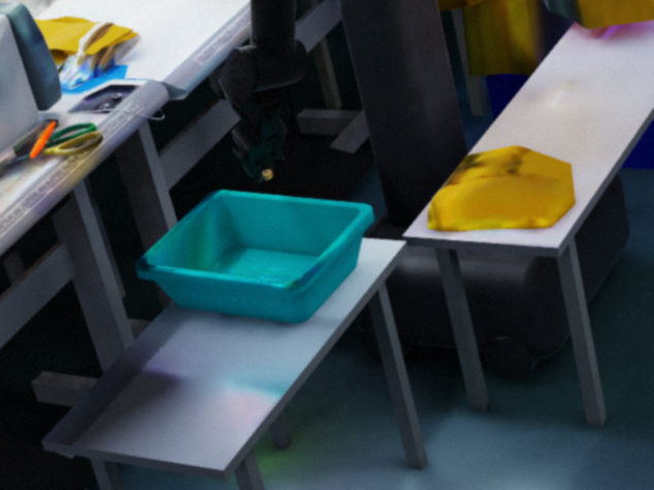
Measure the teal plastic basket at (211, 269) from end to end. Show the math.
Actual size ~ 36.8 cm
Opposite edges: (153, 246), (356, 266)
Size in pixels = sqrt((356 - 153)**2 + (266 - 246)**2) = 204 px
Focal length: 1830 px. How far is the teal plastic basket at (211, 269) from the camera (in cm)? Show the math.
Depth = focal length * actual size / size in pixels = 1830 * 36.8 / 204 = 330.1 cm
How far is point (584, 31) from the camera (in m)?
3.903
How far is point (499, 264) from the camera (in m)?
3.559
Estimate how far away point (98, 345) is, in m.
3.786
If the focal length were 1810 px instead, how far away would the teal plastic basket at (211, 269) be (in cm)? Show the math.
Depth = focal length * actual size / size in pixels = 1810 * 36.8 / 204 = 326.5 cm
